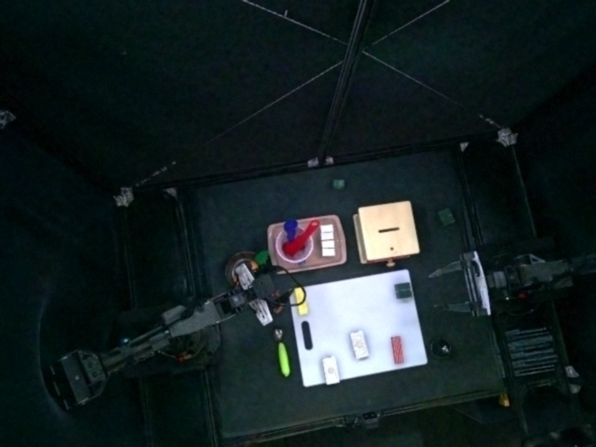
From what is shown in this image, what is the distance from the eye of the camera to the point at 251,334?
1375 millimetres

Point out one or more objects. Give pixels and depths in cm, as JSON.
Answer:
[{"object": "red utensil", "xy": [296, 247], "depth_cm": 136.4}, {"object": "white block", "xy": [330, 360], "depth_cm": 134.3}, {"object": "wooden box", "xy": [383, 241], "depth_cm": 132.9}, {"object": "white board", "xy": [392, 314], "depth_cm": 139.7}]

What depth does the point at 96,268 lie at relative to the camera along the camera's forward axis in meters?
1.16

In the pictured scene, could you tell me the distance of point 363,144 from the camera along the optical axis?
139.8 cm

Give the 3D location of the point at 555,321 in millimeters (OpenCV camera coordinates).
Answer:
(753, 287, 1404)

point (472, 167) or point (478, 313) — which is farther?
point (472, 167)

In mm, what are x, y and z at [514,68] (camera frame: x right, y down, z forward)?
(476, -341, 1055)

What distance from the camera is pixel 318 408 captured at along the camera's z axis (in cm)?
134.7

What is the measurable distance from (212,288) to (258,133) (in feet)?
1.60

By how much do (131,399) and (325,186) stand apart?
0.81 m

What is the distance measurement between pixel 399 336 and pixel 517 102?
2.346ft

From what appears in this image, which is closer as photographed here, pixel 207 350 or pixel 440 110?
pixel 440 110

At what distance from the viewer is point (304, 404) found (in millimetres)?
1347

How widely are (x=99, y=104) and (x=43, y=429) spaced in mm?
571

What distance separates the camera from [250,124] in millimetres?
1100

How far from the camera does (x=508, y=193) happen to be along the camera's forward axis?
1.49 meters

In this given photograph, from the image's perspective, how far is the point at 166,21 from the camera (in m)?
0.68

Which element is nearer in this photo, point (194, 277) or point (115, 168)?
point (115, 168)
